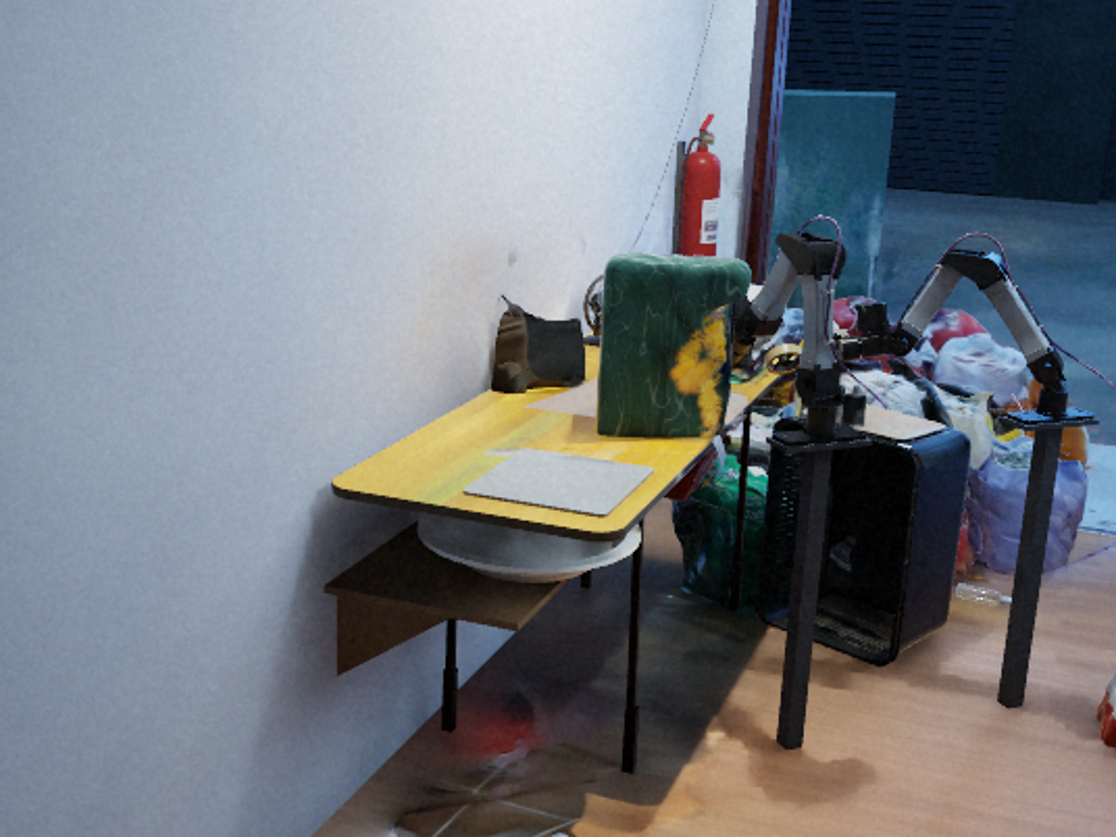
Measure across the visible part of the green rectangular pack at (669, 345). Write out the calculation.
Physical size ≈ 37.8 cm
Endpoints: (660, 439), (679, 256)
Apparent size = sqrt((679 - 660)^2 + (439 - 256)^2) = 184 px
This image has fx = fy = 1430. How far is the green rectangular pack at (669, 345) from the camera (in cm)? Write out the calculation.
Distance = focal length * physical size / apparent size = 1430 * 37.8 / 184 = 293.8 cm
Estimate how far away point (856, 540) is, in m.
3.961
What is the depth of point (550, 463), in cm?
274.9
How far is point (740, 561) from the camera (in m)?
3.867
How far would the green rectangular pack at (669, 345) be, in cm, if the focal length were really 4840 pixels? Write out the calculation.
Distance = focal length * physical size / apparent size = 4840 * 37.8 / 184 = 994.3 cm
